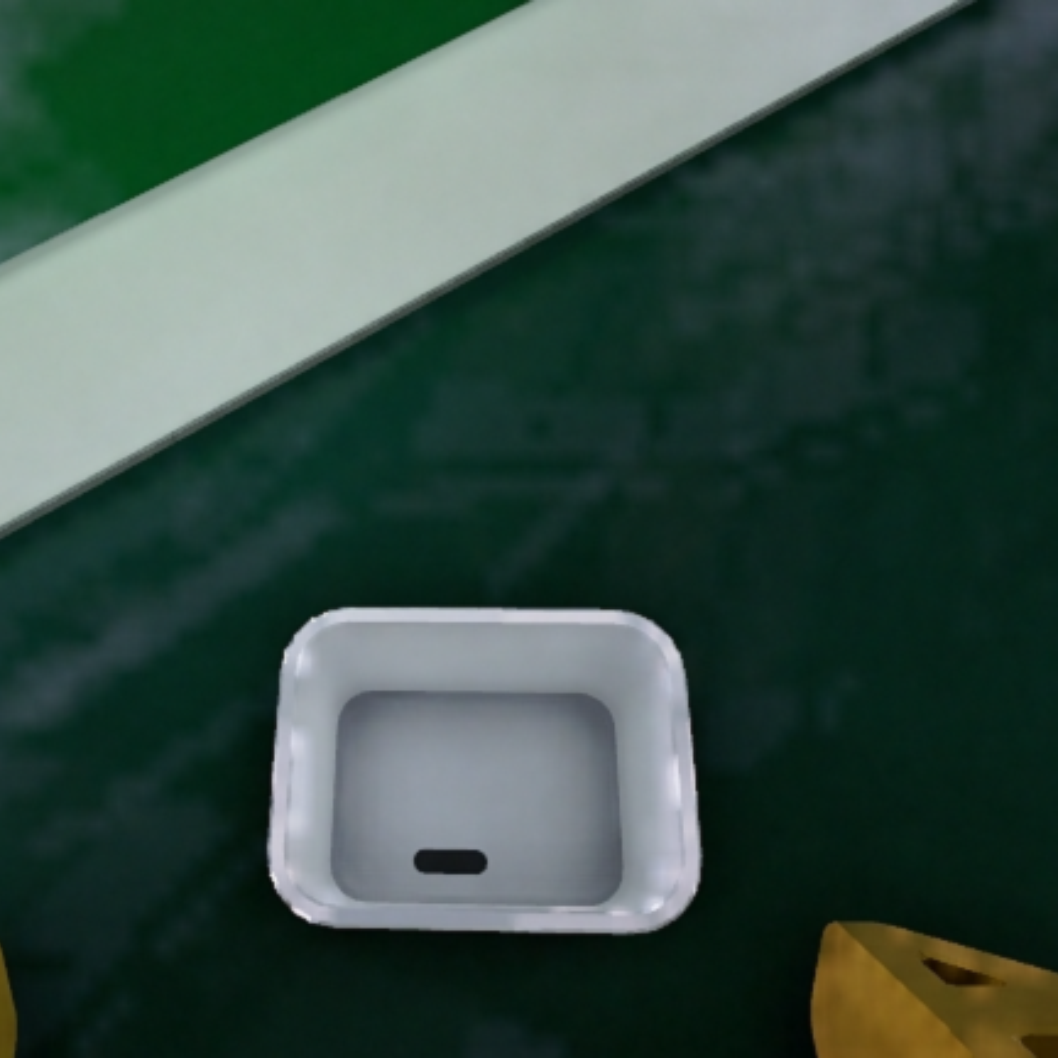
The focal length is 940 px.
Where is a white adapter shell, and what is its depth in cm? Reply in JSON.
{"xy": [395, 716], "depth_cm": 11.9}
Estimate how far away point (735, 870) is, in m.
0.114
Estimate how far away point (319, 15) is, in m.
0.179
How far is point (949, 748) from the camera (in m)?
0.118
